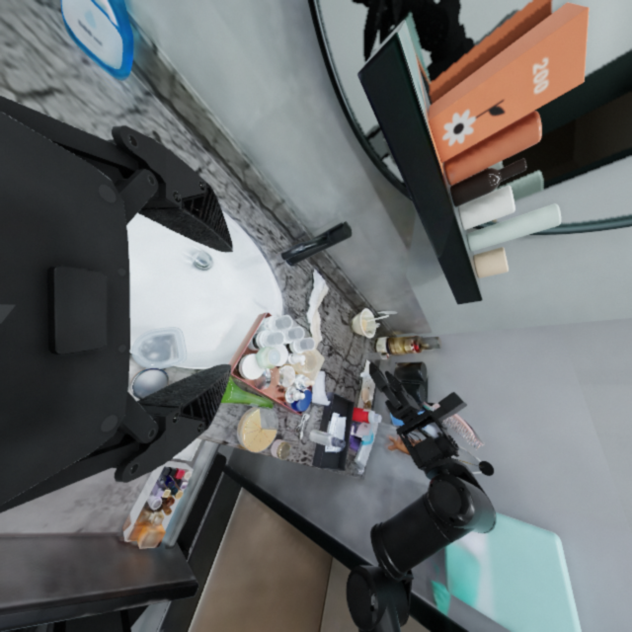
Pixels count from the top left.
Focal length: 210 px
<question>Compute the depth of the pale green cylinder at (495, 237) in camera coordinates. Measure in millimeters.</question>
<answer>Around 382 millimeters</answer>
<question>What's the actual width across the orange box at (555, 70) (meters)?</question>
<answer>Around 0.081 meters</answer>
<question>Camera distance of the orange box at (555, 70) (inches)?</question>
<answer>Around 8.4 inches</answer>
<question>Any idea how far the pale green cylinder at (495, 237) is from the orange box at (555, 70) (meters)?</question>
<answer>Around 0.214 meters</answer>
